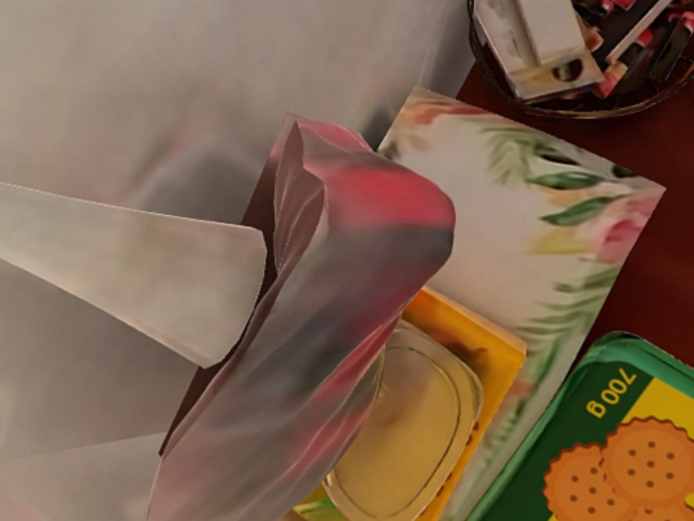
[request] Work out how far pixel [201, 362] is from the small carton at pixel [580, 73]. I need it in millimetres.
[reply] Estimated: 436 mm.
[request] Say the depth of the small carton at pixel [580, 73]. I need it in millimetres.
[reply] 575 mm or so.
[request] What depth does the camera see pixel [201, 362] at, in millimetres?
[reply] 267 mm from the camera.
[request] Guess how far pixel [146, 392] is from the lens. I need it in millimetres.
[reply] Somewhere near 468 mm.
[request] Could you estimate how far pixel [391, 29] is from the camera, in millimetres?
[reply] 543 mm, roughly.
